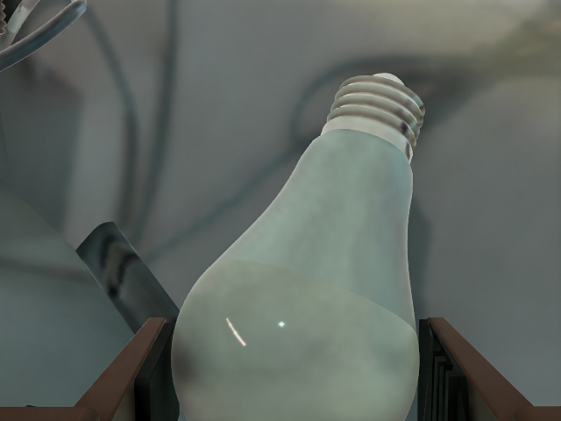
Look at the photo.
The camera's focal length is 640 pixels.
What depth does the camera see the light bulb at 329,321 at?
13.3 centimeters

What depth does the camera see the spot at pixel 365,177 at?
15.8 centimeters

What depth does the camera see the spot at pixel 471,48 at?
21.2 centimeters

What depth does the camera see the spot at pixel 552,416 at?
10.0 centimeters

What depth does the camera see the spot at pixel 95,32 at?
26.9 centimeters

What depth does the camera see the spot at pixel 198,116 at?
25.4 centimeters

